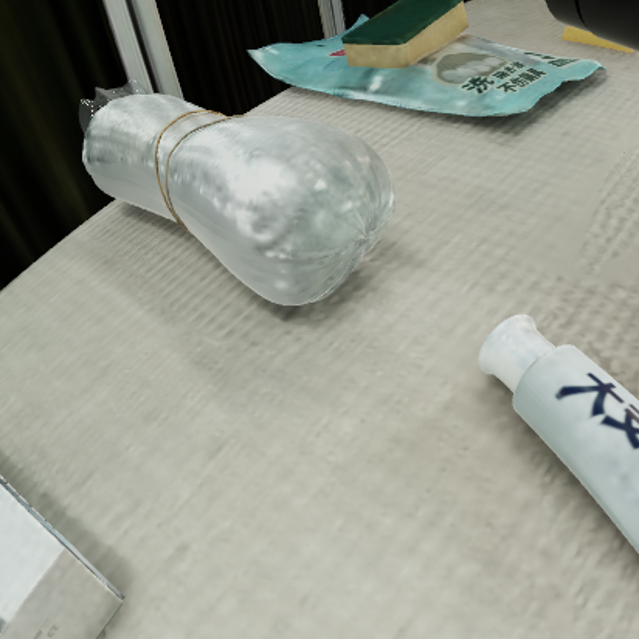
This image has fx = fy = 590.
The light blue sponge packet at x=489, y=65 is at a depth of 411 millimeters.
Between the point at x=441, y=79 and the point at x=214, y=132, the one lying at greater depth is the point at x=441, y=79.
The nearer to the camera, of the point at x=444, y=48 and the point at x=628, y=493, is the point at x=628, y=493.
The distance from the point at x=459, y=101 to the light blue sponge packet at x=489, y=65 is 49 millimeters.
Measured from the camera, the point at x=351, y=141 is 238 millimeters away.
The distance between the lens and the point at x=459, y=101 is 396 millimeters.
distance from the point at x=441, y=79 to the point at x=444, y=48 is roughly 58 millimeters
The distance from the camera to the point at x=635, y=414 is 167 millimeters.
